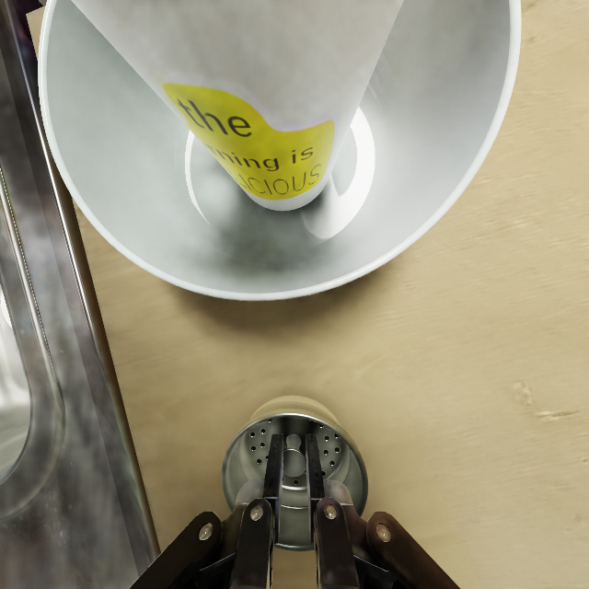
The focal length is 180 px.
The point at (61, 280) vs the point at (257, 418): how much deeper into the scene is the first?
a. 5.3 cm
b. 2.8 cm
c. 1.5 cm
a
Tell me if the point at (69, 409) is nearer to the camera than 36 cm.
a. No
b. Yes
b
Along the camera's optical axis, how much farther is the point at (386, 449) than the point at (440, 213)?
a. 12.5 cm
b. 3.7 cm
c. 22.8 cm
d. 6.8 cm
d
Is the point at (62, 170) less than 18 cm out from the lens?
a. Yes
b. No
a
distance camera the point at (181, 282)
a. 7.0 cm
b. 12.2 cm
c. 21.1 cm
a
Estimate the true distance between the point at (386, 449) and the point at (257, 418).
a. 18.5 cm
b. 10.0 cm
b
Please compute the straight-line distance between the point at (181, 282) and the point at (61, 280).
a. 17.4 cm
b. 9.2 cm
c. 4.8 cm
d. 32.9 cm
a
